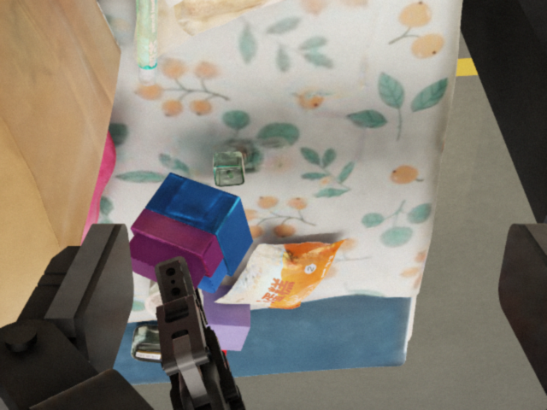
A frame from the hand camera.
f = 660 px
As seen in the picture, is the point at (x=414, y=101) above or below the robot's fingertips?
above
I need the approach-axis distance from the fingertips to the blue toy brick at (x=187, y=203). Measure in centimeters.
29.6
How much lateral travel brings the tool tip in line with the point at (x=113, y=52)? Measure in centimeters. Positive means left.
+12.0
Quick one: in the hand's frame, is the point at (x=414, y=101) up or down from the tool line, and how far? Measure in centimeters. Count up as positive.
-8.5
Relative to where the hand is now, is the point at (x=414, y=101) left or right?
right
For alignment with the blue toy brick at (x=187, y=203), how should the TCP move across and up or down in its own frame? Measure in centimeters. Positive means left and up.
(+7.3, -14.0)
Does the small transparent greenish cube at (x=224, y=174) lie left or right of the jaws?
left
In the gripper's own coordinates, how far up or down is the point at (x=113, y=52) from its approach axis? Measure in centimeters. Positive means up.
-3.4
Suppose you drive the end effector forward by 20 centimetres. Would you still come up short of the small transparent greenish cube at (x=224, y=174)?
yes
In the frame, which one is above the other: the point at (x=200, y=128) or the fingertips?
the point at (x=200, y=128)
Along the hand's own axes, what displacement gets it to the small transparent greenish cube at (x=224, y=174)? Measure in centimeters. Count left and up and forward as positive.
(+5.1, -14.9, +36.7)
